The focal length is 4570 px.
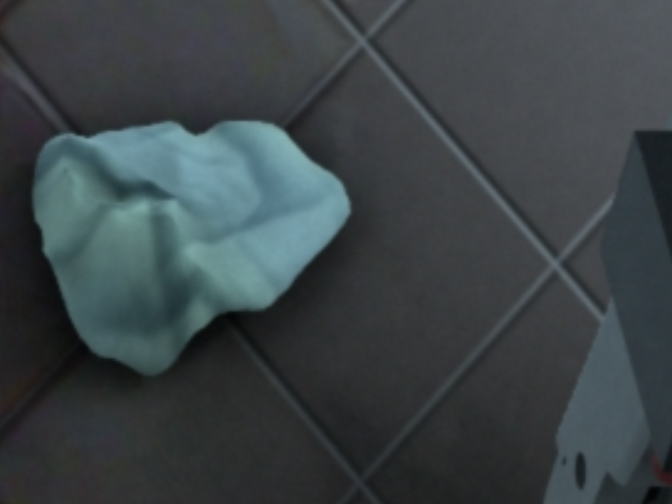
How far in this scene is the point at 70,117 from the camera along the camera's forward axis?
100.0cm

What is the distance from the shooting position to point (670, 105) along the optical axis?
1011 millimetres

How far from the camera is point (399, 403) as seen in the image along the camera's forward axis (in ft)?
3.207

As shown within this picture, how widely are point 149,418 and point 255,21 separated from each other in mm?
98

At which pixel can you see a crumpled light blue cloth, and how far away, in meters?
[144,268], 0.957 meters

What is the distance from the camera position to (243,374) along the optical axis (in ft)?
3.208

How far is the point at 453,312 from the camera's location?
0.987 metres

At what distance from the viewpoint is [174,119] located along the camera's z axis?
3.286 ft

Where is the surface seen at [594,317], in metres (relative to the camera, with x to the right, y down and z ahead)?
(0.056, 0.014, 0.989)

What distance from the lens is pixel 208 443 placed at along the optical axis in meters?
0.971

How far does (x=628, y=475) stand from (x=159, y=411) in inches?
11.80

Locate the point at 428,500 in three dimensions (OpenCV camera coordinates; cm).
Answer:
(2.0, 5.2, 96.9)

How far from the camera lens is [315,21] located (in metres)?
1.014
